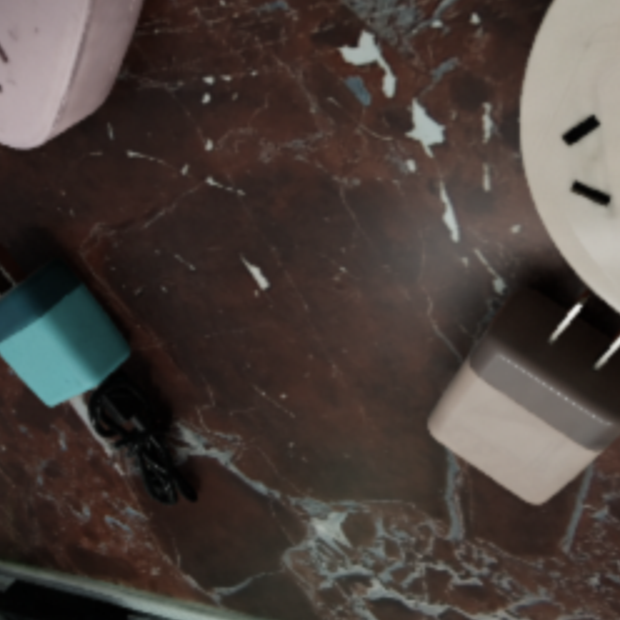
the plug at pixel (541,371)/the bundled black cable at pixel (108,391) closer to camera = plug
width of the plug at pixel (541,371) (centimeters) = 4.1
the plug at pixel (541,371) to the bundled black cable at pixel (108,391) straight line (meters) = 0.178
